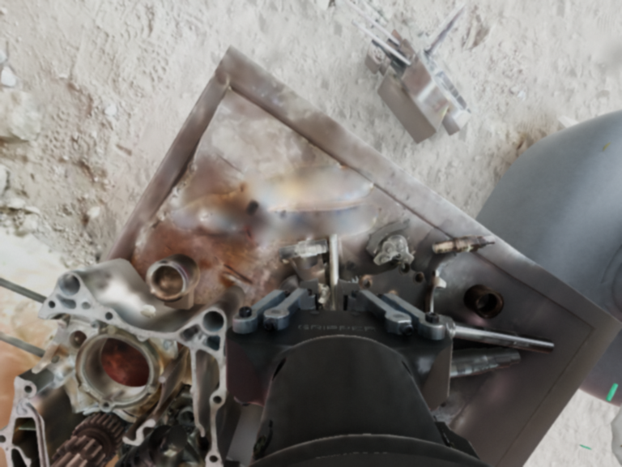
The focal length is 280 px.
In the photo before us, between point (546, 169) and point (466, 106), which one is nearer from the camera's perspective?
point (546, 169)

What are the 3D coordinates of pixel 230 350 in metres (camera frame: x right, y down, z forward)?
(-0.032, 0.046, 0.109)

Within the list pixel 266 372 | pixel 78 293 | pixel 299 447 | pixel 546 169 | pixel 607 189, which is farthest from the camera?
pixel 546 169

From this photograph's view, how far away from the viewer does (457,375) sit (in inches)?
10.85

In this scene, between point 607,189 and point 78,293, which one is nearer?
point 78,293

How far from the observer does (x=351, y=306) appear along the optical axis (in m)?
0.159

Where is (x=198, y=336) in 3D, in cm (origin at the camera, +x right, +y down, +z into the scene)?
(-9.3, 8.5, 22.8)

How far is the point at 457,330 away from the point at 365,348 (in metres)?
0.234

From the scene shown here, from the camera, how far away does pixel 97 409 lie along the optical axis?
0.260 metres

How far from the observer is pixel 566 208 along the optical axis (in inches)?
18.95

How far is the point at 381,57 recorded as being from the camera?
0.604 metres

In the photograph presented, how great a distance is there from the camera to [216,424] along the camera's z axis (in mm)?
239

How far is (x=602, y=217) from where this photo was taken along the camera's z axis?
473 millimetres

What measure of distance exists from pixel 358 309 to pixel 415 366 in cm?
5.6

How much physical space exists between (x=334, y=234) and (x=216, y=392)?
6.77 inches

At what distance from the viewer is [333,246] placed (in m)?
0.271

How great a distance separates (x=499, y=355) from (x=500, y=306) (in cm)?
5.2
